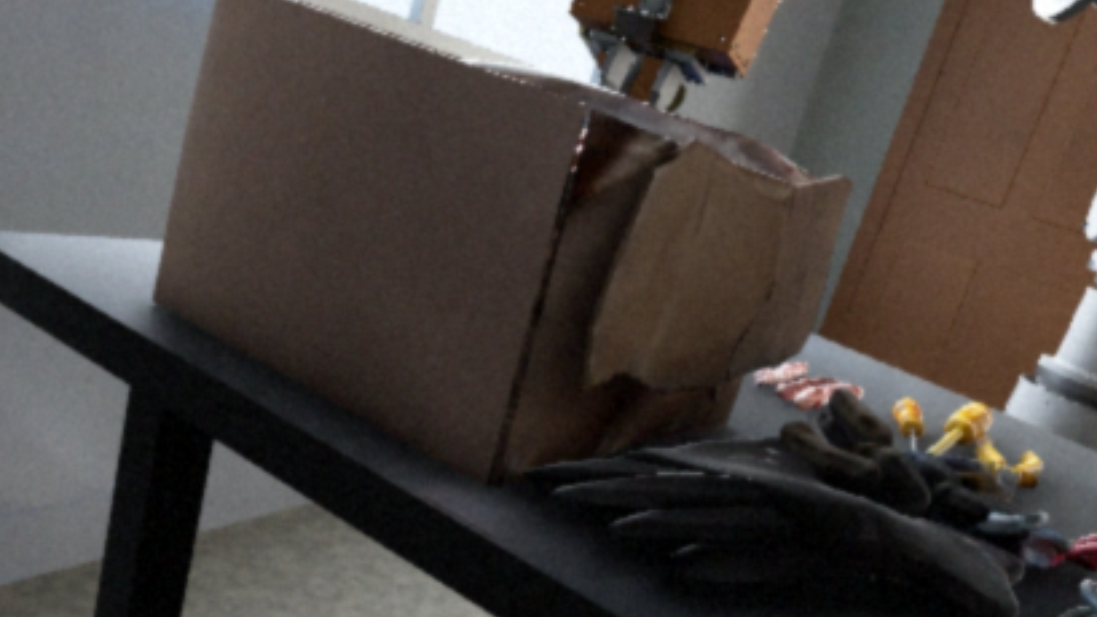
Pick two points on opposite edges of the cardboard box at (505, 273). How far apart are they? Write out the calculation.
Actual size ≈ 35.5 cm
Edges: (177, 177), (790, 358)
Size in pixels = √((790 − 177)² + (358 − 177)²) = 639 px
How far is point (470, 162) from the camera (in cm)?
40.6
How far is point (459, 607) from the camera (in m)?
1.748
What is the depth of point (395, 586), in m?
1.749
